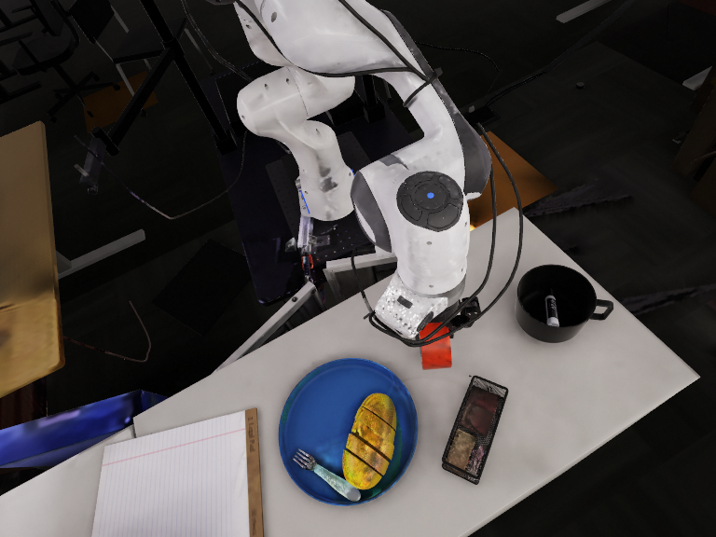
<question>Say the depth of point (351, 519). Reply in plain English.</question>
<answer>It's 67.6 cm away.</answer>
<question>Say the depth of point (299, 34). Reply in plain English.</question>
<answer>It's 47.6 cm away.</answer>
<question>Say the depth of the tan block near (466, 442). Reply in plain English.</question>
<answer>It's 70.4 cm away.</answer>
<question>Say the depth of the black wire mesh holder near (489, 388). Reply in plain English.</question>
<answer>It's 72.1 cm away.</answer>
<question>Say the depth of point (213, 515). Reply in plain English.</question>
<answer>It's 71.0 cm away.</answer>
